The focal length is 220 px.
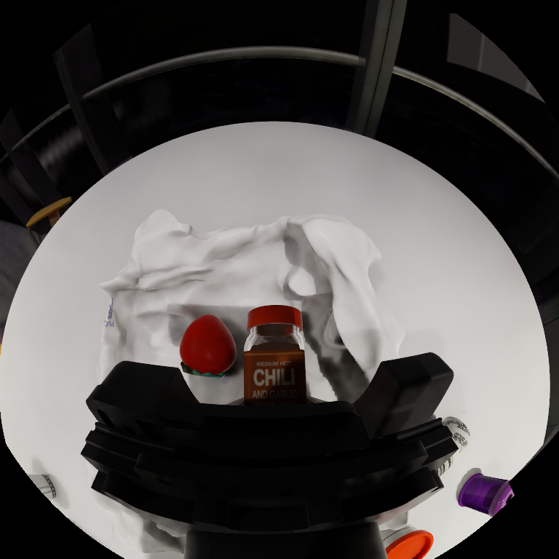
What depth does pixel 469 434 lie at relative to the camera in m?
0.104

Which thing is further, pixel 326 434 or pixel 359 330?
pixel 359 330

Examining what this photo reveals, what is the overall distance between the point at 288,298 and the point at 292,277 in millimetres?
36

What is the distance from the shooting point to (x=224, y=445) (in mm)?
29

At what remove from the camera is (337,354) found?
0.163 meters

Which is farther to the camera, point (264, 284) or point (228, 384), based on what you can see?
point (264, 284)

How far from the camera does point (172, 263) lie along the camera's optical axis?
0.143 m

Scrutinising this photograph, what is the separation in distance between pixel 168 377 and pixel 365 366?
0.326 ft

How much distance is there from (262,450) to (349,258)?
4.62 inches

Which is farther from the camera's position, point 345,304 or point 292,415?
point 345,304

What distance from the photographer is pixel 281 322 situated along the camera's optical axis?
5.96 inches

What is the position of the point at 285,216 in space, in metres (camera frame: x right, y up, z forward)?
(0.005, 0.046, 0.157)

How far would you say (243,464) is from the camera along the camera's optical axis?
2.7 centimetres

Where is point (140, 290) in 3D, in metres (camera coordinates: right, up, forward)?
(-0.115, -0.009, 0.157)

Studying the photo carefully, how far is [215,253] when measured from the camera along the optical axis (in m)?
0.165

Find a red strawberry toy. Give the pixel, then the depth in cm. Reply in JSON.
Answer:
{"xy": [211, 343], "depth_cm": 14.6}

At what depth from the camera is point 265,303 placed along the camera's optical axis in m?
0.203

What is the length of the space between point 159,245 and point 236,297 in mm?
85
